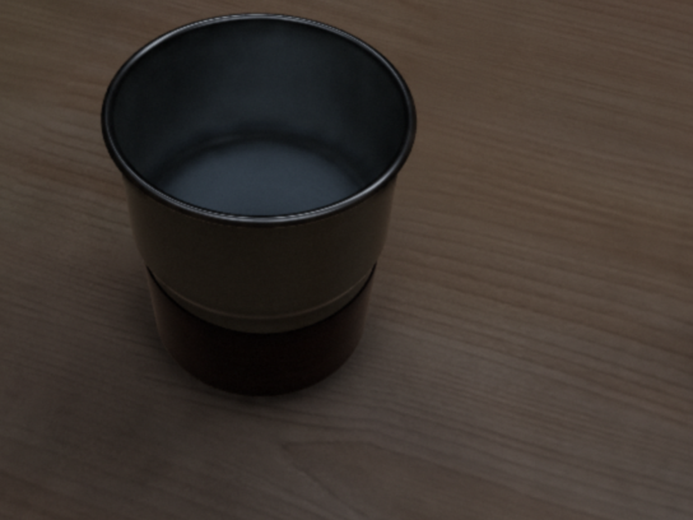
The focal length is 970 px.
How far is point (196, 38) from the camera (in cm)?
26.2
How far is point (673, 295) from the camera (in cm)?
32.0
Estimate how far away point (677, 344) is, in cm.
30.8
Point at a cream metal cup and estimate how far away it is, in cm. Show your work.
Location: (210, 112)
Edges: (228, 15), (331, 374)
Apparent size = √((331 - 228)² + (374 - 15)²) = 373 px
Physical size ≈ 10.5 cm
Distance = focal length × physical size / apparent size = 970 × 10.5 / 373 = 27.3 cm
